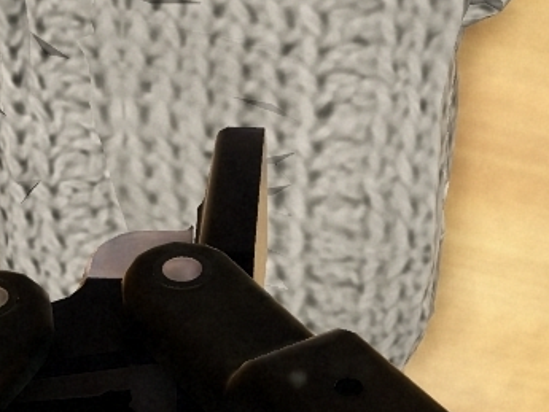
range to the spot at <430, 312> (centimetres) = 25
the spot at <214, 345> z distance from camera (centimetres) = 11
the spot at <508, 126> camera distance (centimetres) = 24
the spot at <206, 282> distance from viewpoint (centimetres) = 11
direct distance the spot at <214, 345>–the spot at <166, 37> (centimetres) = 13
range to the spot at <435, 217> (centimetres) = 24
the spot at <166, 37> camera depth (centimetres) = 23
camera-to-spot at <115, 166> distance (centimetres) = 24
